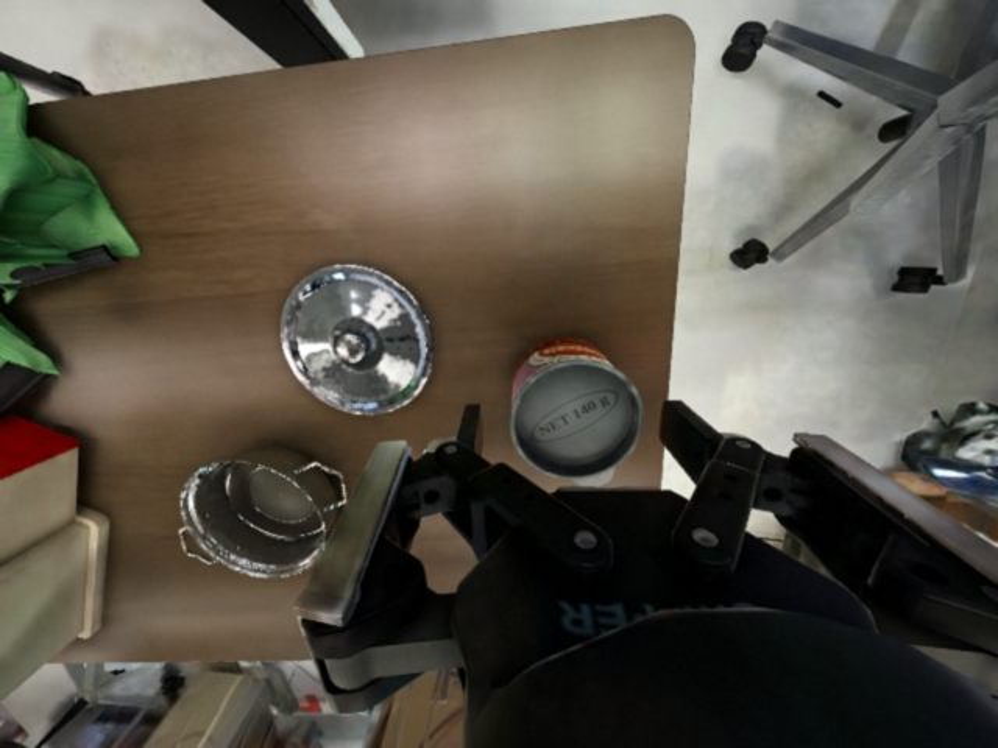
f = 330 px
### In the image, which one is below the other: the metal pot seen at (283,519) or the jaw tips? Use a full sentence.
In the image, the metal pot seen at (283,519) is below the jaw tips.

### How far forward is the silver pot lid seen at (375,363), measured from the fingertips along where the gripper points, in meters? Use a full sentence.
Along the tool axis, the silver pot lid seen at (375,363) sits beyond the tool tip by 0.046 meters.

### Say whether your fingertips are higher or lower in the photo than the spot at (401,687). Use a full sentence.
In the photo, the fingertips appear higher than the spot at (401,687).

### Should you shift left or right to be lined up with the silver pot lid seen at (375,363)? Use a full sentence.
Relative to the end effector, the silver pot lid seen at (375,363) falls on the left.

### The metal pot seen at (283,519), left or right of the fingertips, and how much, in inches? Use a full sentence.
Compared with the fingertips, the metal pot seen at (283,519) sits off to the side by 8.1 inches left.

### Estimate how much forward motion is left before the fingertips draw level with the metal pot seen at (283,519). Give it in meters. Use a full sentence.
The along-axis distance from the fingertips to the metal pot seen at (283,519) works out to 0.046 meters.

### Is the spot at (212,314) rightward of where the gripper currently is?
No

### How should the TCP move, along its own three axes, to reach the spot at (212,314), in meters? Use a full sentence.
Measured from the fingertips in the gripper frame, the spot at (212,314) lies 0.219 meters left, 0.038 meters up and 0.052 meters forward.

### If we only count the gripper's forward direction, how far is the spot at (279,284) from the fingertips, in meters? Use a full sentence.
The spot at (279,284) lies ahead of the gripper tips, along the gripper axis, by 0.052 meters.

